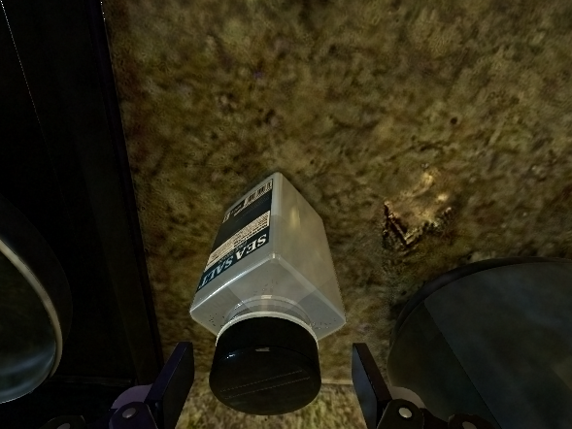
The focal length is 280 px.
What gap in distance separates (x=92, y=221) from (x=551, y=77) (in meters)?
0.378

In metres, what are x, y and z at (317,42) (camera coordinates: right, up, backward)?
(0.023, 0.129, -0.207)

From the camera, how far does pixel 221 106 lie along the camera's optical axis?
0.228 metres

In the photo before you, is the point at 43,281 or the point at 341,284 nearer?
the point at 43,281

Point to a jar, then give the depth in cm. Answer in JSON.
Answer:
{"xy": [260, 265], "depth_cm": 14.8}

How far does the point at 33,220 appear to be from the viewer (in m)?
0.221

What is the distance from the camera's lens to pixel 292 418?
1.243 feet

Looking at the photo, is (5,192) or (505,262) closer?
(5,192)

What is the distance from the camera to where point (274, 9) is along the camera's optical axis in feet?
0.645

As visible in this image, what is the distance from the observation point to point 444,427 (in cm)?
9.6

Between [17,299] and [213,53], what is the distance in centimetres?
26.9

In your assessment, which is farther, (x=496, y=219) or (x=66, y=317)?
(x=496, y=219)

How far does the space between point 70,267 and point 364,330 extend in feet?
1.099

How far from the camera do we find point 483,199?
27.4 centimetres

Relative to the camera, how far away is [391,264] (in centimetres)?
31.3

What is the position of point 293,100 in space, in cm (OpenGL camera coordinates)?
(0.6, 9.4, -22.7)

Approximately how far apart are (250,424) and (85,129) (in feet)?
1.276

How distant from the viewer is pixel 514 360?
0.208 meters
